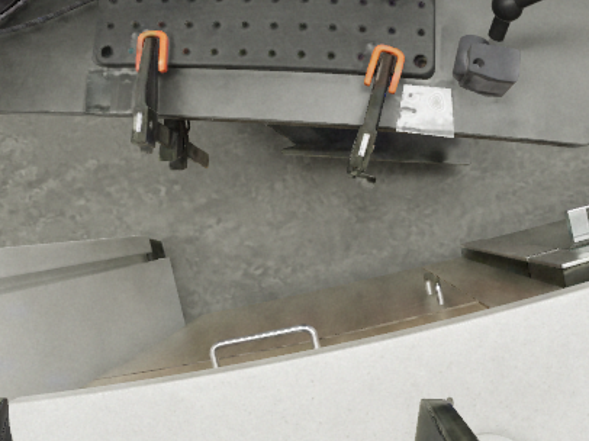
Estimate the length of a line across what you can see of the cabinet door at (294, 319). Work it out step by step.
Actual size ≈ 45.1 cm
Edges: (133, 355), (450, 285)
Apparent size = sqrt((450 - 133)^2 + (355 - 285)^2) = 325 px
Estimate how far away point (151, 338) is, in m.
1.133
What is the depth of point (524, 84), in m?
0.489
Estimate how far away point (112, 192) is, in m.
1.421
